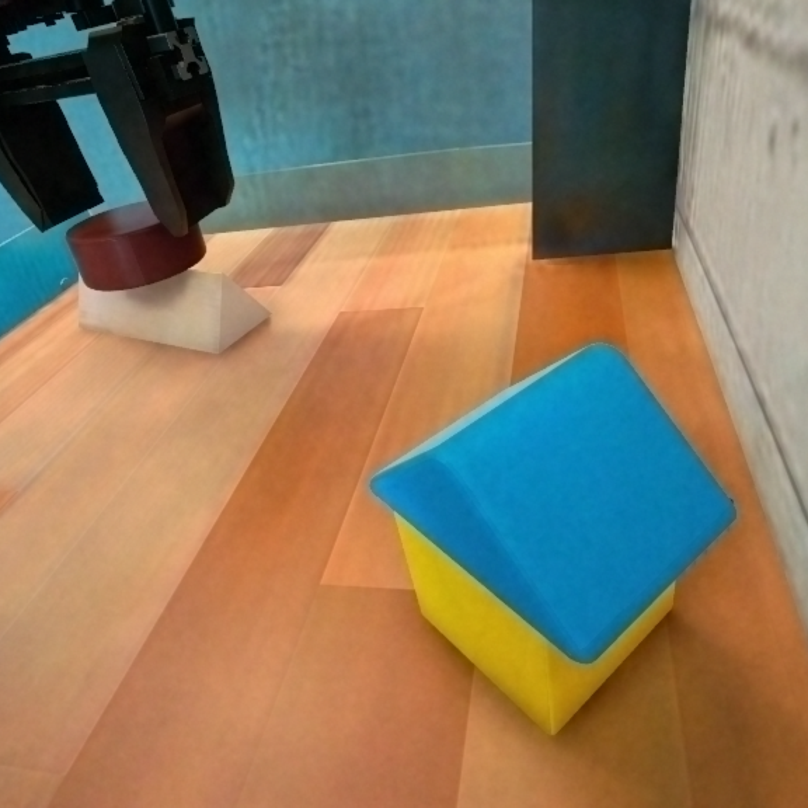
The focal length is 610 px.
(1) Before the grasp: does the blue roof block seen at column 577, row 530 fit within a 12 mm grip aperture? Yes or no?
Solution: no
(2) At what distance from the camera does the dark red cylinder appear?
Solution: 182 mm
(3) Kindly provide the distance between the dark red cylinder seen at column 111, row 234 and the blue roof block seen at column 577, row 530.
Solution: 172 mm
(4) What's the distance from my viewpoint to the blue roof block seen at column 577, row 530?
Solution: 65 mm
